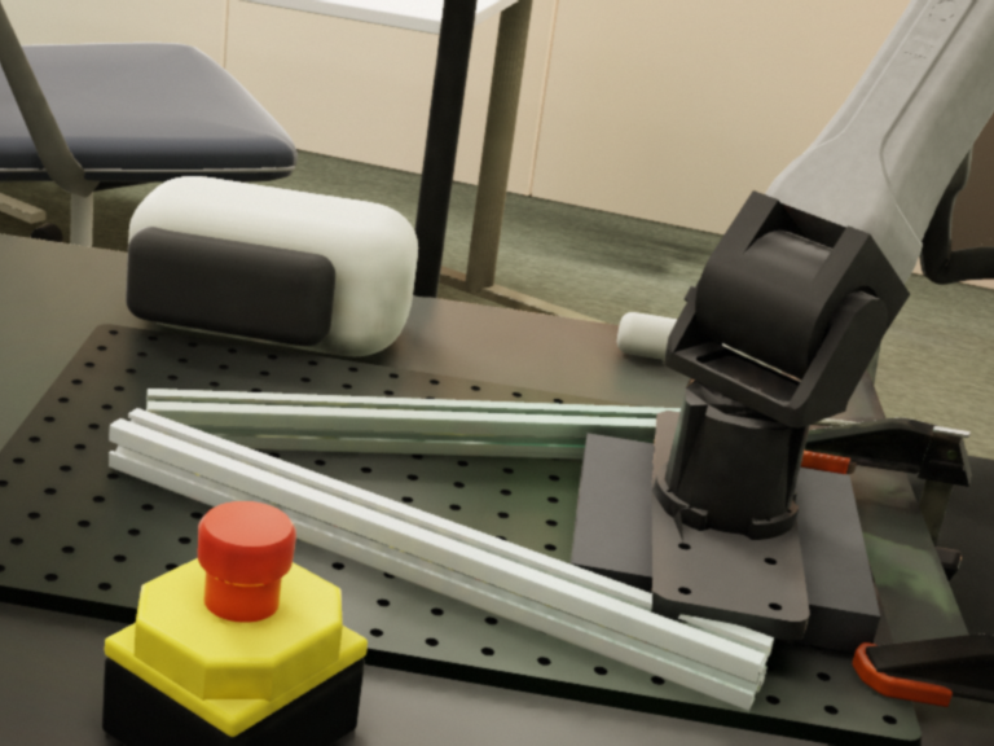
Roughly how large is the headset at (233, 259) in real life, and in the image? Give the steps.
Physical size ≈ 17.8 cm
Edge pixels: (128, 244), (414, 287)
Size in the image = √((414 - 128)² + (287 - 244)²) = 289 px
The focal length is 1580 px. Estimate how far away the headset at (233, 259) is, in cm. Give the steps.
Distance from the camera = focal length × physical size / size in the image = 1580 × 17.8 / 289 = 97.3 cm
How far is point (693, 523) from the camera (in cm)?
76.0
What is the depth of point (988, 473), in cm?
119.4
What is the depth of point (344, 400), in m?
0.862
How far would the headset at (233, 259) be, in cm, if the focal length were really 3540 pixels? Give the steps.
Distance from the camera = focal length × physical size / size in the image = 3540 × 17.8 / 289 = 218.0 cm
